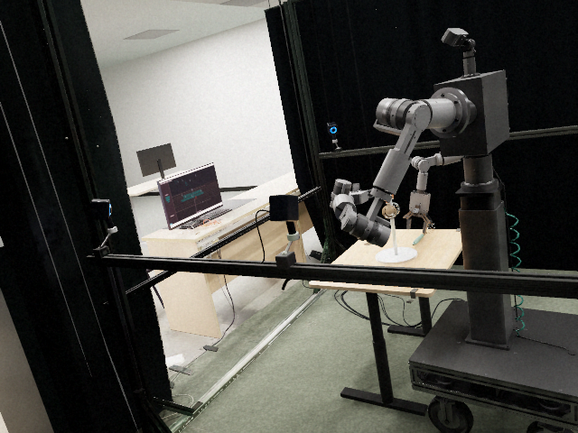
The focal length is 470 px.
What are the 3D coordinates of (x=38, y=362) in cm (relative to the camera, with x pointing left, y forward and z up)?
(113.1, 209.9, -65.8)

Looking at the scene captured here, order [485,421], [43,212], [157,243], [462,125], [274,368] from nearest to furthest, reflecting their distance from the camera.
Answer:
[462,125], [43,212], [485,421], [274,368], [157,243]

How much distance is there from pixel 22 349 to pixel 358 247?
1705 millimetres

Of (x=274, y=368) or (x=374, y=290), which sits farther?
(x=274, y=368)

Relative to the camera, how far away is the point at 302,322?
3.277 metres

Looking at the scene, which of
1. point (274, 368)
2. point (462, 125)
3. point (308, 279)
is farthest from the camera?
point (274, 368)

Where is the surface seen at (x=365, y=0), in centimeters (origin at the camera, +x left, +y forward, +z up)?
(-53.5, 326.0, 151.6)

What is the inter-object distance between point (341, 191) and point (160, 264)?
71.7 cm

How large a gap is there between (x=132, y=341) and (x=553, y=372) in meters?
1.726

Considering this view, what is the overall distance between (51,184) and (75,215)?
0.173 meters

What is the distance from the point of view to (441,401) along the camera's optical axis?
6.411ft

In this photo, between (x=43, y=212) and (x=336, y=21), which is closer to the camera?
(x=43, y=212)

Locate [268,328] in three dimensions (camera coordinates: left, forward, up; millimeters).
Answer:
(143, 3279, -793)

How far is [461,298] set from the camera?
3.192m

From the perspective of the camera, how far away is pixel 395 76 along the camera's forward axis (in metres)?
3.309

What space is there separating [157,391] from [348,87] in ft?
8.037

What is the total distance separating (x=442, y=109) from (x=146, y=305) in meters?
1.694

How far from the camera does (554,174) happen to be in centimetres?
297.5

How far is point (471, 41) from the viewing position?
65.11 inches

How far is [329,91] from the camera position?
3.596m

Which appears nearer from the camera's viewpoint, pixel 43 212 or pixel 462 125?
pixel 462 125

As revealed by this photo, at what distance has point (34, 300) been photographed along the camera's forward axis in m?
1.804

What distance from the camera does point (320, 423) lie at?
225.5cm
